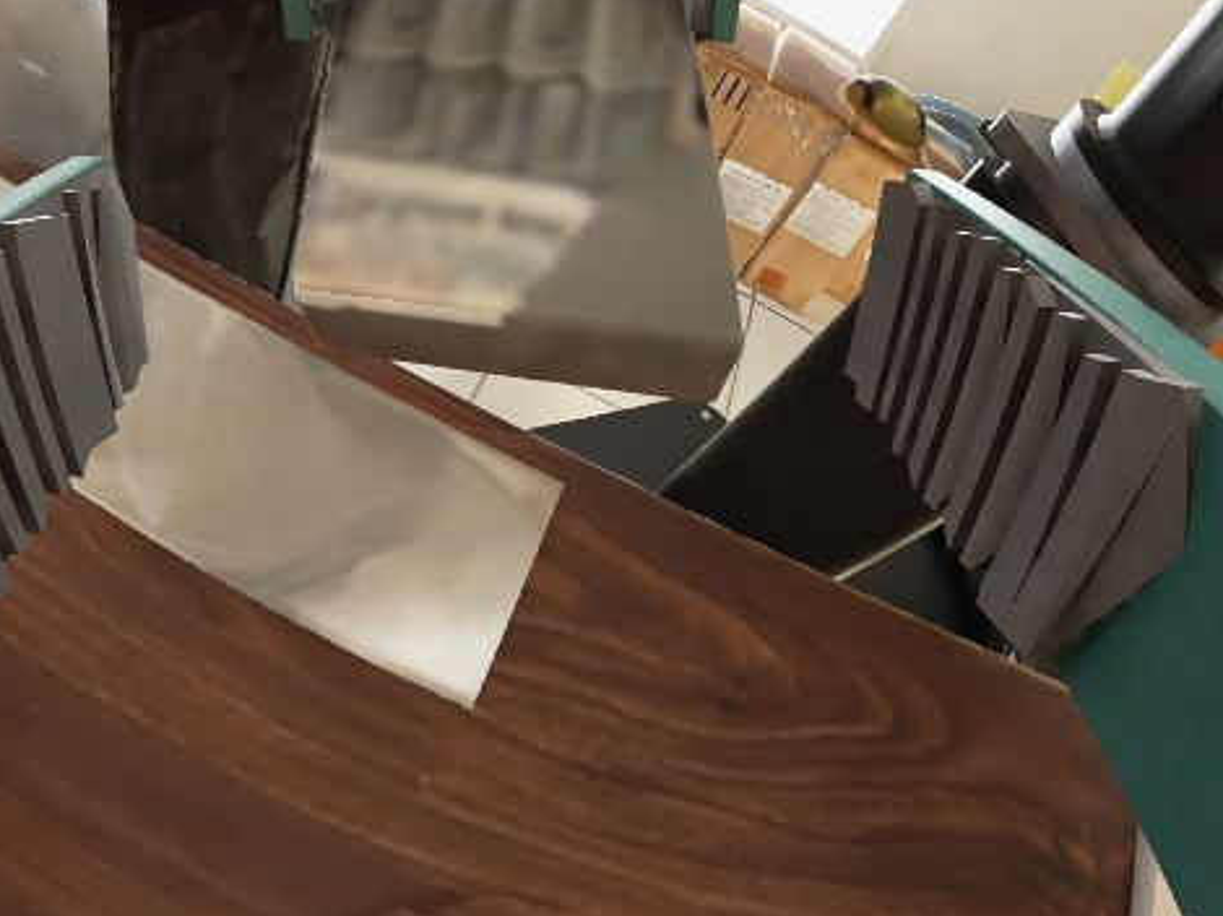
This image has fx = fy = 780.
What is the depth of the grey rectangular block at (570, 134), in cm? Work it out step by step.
True size ≈ 5.7 cm
Endpoints: (322, 102), (715, 154)
Apparent size = √((715 - 322)² + (154 - 102)²) = 396 px
Depth = focal length · true size / apparent size = 780 · 5.7 / 396 = 11.2 cm
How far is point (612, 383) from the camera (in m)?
0.105
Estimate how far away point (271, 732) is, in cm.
22.6
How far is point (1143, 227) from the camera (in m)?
0.263
